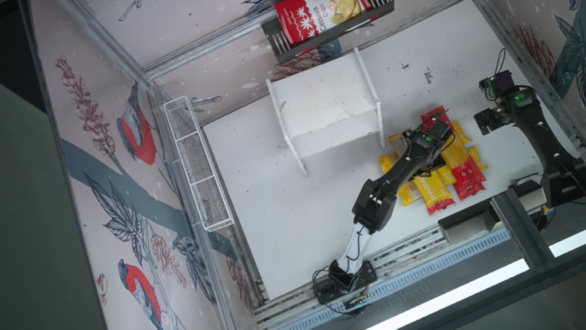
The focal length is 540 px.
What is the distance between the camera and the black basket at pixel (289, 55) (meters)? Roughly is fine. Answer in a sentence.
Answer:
Seen from the camera, the black basket at pixel (289, 55) lies at a depth of 1.7 meters.
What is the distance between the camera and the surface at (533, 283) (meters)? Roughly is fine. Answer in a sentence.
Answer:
Seen from the camera, the surface at (533, 283) lies at a depth of 0.7 meters.
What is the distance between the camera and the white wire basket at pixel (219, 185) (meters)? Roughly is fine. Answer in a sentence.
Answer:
Seen from the camera, the white wire basket at pixel (219, 185) lies at a depth of 1.6 meters.
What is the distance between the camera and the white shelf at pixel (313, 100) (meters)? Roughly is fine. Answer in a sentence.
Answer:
Seen from the camera, the white shelf at pixel (313, 100) lies at a depth of 1.6 meters.
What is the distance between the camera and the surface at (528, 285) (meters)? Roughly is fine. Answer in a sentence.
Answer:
Seen from the camera, the surface at (528, 285) lies at a depth of 0.7 meters.
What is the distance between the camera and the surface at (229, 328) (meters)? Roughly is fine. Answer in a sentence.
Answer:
Seen from the camera, the surface at (229, 328) lies at a depth of 1.4 meters.
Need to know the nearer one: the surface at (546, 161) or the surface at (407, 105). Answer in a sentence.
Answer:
Between the surface at (407, 105) and the surface at (546, 161), the nearer to the camera turns out to be the surface at (546, 161).
